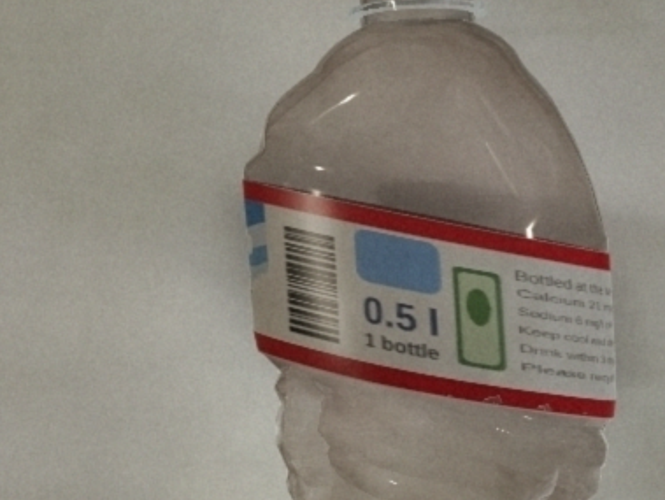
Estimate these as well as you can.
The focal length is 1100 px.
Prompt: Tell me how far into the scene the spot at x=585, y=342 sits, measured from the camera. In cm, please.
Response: around 23.1 cm

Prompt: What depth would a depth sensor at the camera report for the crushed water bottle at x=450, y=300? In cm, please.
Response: around 22.5 cm

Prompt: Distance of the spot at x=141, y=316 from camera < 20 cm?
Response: no

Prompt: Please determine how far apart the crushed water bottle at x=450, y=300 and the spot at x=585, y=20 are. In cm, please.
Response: around 8.7 cm

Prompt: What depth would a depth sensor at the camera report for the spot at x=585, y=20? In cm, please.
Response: around 26.8 cm

